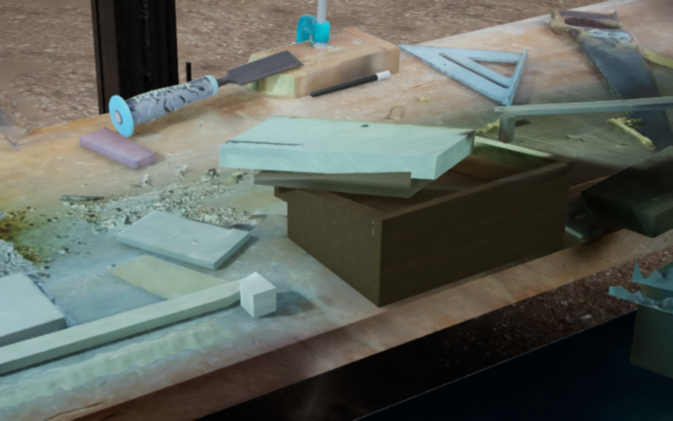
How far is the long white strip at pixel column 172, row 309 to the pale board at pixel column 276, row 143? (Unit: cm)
20 cm
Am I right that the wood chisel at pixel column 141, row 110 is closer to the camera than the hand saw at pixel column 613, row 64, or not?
yes
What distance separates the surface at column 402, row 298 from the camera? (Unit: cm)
118 cm
